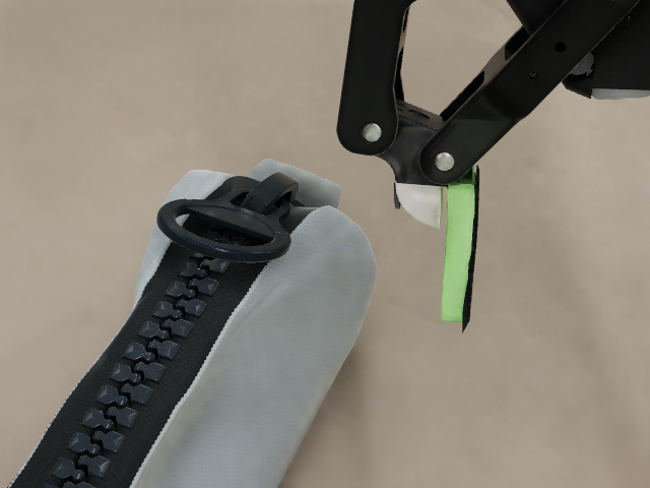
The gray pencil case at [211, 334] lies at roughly 40 cm from the camera.
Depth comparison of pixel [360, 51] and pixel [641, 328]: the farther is pixel [641, 328].
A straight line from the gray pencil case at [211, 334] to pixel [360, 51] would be 11 cm long.
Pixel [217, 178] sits 45 cm from the camera.
